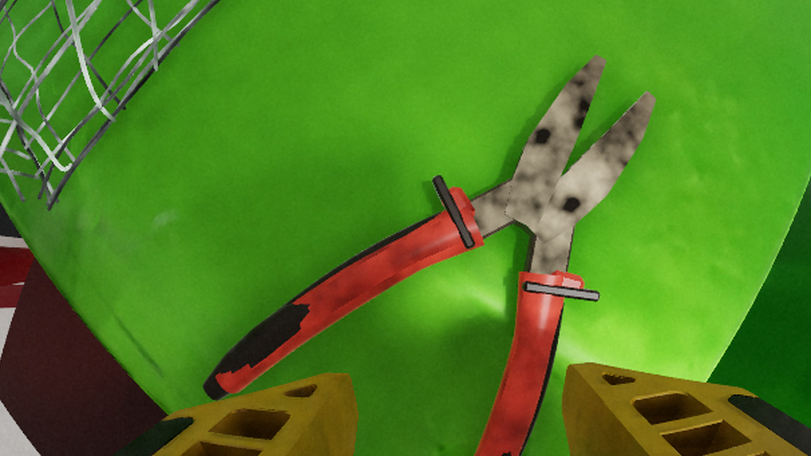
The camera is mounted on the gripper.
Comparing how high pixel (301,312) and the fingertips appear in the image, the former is higher.
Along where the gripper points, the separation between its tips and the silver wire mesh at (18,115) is 1.3cm.
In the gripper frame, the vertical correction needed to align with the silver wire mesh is 6.2cm up.
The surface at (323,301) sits 5.4cm from the gripper's fingertips.
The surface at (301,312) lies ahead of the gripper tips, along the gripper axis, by 3.6cm.
